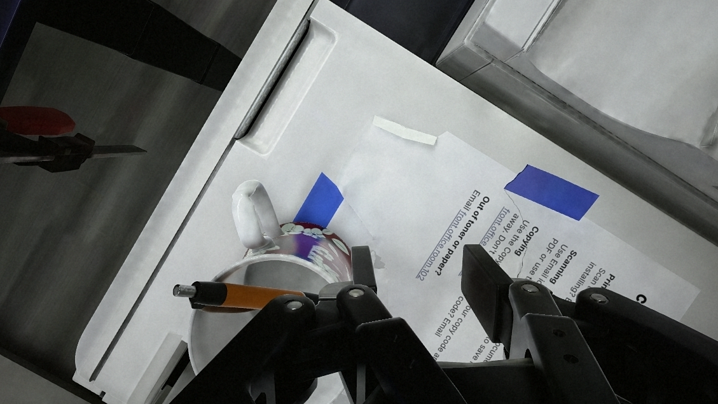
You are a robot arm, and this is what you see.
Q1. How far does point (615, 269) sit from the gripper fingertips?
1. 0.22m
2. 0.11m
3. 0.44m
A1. 1.

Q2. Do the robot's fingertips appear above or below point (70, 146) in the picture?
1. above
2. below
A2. 2.

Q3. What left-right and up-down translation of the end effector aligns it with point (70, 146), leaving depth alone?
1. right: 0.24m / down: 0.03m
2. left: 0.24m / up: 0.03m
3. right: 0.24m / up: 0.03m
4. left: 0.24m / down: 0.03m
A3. 2.

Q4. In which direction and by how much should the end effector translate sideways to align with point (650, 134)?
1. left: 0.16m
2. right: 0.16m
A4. 2.

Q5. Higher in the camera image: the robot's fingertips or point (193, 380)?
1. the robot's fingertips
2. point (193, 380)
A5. 1.

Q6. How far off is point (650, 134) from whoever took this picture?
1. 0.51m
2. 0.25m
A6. 2.

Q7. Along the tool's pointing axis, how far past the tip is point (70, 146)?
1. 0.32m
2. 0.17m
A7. 2.

